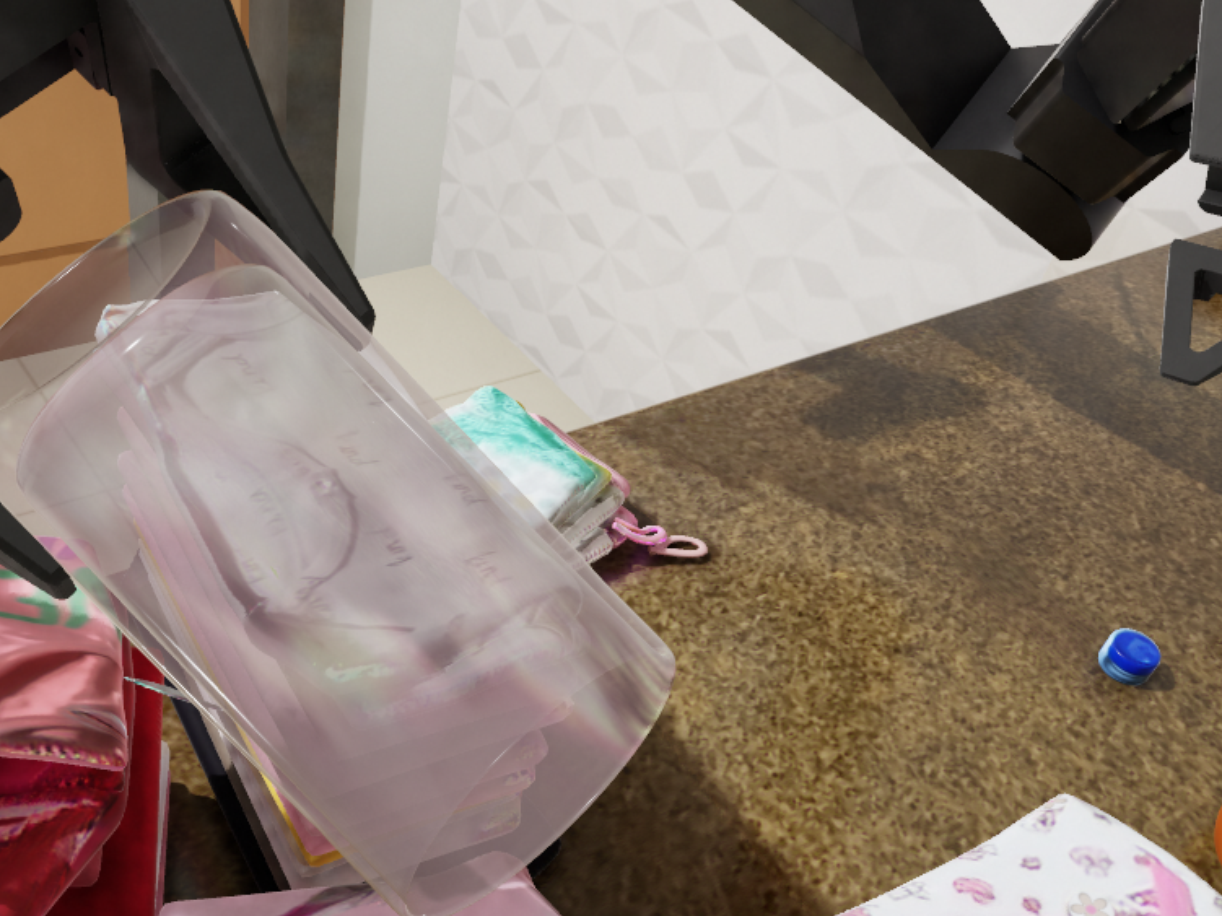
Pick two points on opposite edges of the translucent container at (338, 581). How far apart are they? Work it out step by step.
Real size ≈ 12.2 cm
Edge pixels: (52, 279), (570, 825)
Apparent size = √((570 - 52)² + (825 - 279)²) = 753 px
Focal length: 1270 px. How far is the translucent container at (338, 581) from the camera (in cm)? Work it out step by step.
Distance = focal length × real size / apparent size = 1270 × 12.2 / 753 = 20.6 cm
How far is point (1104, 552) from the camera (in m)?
0.875
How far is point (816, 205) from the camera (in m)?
1.831
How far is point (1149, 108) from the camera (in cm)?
64.0
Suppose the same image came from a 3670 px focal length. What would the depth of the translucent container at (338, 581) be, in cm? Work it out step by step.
Distance = focal length × real size / apparent size = 3670 × 12.2 / 753 = 59.5 cm
